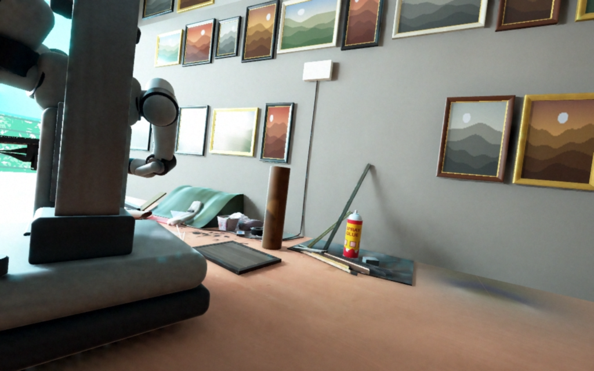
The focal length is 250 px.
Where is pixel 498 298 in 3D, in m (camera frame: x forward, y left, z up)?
(1.044, -0.840, -0.470)

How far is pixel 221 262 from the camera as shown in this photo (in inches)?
40.67

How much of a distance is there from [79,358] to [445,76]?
5.981 ft

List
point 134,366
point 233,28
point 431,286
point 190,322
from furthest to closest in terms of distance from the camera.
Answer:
point 233,28, point 431,286, point 190,322, point 134,366

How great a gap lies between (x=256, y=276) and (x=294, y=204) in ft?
2.807

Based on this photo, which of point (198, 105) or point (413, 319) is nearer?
point (413, 319)

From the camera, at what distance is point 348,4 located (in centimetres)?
164.3

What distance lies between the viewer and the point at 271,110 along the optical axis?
1.893 metres

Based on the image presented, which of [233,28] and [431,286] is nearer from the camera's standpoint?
[431,286]

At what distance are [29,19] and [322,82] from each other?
146.4cm

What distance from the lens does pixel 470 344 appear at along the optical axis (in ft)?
2.262

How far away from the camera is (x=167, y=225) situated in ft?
5.335

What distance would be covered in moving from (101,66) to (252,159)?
147.2 centimetres

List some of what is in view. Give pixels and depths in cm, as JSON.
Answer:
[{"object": "framed rectangular panel", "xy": [235, 251], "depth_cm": 120.7}, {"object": "brown roll", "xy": [272, 201], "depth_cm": 134.0}]

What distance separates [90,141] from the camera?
0.497 meters

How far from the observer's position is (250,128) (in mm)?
1974

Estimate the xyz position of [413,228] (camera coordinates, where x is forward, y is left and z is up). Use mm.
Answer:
(1455, -679, -251)

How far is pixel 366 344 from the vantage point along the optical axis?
63.9 cm
